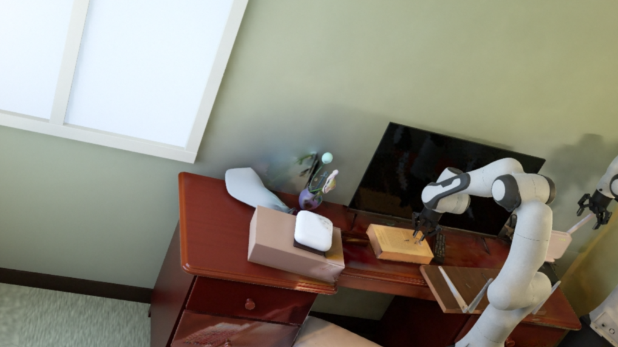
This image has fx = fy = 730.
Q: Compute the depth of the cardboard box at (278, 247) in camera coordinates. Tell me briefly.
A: Somewhere near 2.53m.
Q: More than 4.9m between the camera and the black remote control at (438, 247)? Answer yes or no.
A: No
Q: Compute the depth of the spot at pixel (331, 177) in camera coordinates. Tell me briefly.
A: About 2.77m from the camera.
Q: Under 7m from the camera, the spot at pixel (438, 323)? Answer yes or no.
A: Yes
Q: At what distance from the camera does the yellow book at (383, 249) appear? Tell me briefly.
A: I'd estimate 2.82m.
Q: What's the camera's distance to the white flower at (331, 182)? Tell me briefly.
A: 2.79m, roughly.
